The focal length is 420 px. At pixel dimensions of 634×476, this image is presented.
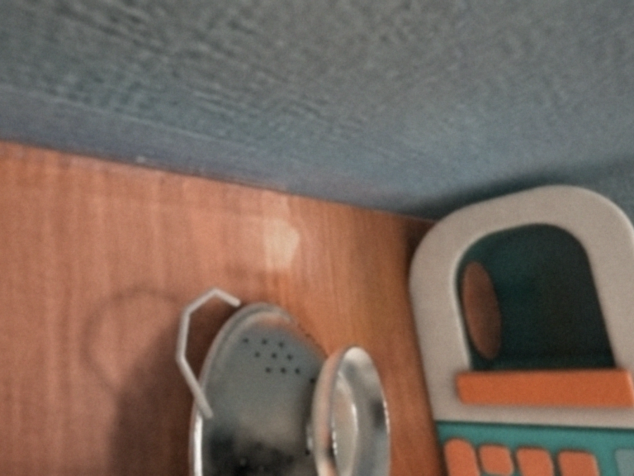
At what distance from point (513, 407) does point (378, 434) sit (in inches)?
5.94

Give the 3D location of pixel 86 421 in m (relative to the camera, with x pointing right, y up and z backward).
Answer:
(-0.074, -0.059, -0.135)

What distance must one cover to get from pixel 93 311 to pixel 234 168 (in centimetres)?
8.8

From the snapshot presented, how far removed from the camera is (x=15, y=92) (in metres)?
0.114

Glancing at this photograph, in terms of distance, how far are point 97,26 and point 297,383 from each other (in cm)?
12.6

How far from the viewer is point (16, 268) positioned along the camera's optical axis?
0.128 m

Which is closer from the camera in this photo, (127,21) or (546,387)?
(127,21)

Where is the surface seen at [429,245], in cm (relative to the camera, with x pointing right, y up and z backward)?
(8.7, -0.6, -32.8)

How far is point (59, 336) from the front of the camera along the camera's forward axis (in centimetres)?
13.4

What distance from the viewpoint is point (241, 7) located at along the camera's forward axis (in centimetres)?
9.6

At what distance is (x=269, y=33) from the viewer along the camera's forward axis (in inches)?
4.19

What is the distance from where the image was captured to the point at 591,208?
0.874 feet

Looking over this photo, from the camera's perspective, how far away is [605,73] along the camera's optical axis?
16.0 centimetres

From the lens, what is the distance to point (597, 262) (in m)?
0.264

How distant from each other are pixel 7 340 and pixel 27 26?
87 mm

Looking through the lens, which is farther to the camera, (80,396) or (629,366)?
(629,366)

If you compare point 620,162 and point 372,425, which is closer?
point 372,425
